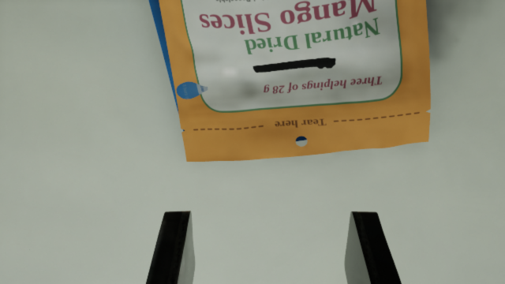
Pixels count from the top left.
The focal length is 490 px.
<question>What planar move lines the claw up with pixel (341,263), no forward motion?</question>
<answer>I'd say 63 mm right and 181 mm down.</answer>
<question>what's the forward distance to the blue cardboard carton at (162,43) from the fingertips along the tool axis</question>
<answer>Approximately 165 mm.</answer>
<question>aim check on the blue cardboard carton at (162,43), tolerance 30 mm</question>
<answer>No</answer>
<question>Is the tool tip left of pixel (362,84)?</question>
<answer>Yes</answer>
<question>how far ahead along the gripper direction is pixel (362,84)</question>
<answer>About 143 mm.</answer>
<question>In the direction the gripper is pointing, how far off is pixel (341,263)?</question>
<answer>Close to 166 mm.</answer>
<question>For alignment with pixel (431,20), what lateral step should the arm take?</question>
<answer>Maybe 107 mm right.</answer>
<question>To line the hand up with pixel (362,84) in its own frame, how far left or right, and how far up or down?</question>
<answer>Move 56 mm right and 20 mm down.</answer>
